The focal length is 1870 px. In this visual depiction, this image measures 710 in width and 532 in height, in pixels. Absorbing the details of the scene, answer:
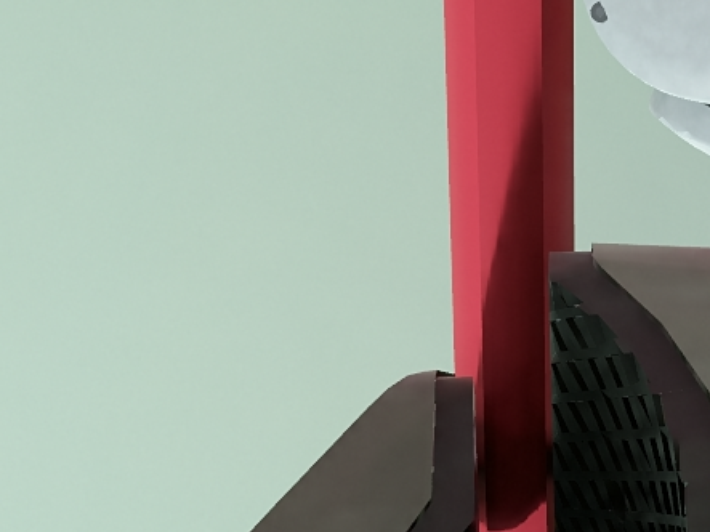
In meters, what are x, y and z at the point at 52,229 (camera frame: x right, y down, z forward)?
(-0.305, -0.037, 1.931)

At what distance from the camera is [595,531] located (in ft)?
0.342

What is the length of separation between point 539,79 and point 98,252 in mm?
1831

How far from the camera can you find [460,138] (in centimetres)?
12.5

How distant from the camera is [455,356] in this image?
0.433 feet

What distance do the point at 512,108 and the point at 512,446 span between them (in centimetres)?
2.5

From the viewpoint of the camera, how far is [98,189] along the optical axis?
1919 mm

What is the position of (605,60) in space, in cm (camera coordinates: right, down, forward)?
(24.9, -20.6, 185.0)

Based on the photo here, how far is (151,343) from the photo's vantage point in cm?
194.6

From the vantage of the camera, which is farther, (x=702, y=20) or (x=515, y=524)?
(x=702, y=20)

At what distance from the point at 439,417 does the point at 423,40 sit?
1.762 metres

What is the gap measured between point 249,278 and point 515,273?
1.802 metres

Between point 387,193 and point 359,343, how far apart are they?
0.524ft

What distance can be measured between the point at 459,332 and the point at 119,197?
1.806 m

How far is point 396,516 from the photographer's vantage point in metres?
0.109

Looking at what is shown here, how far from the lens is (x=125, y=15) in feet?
6.175

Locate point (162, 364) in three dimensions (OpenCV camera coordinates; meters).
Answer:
(-0.197, 0.101, 1.950)

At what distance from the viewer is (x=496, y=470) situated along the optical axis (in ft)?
0.430

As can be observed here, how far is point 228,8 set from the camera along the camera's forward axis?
73.71 inches
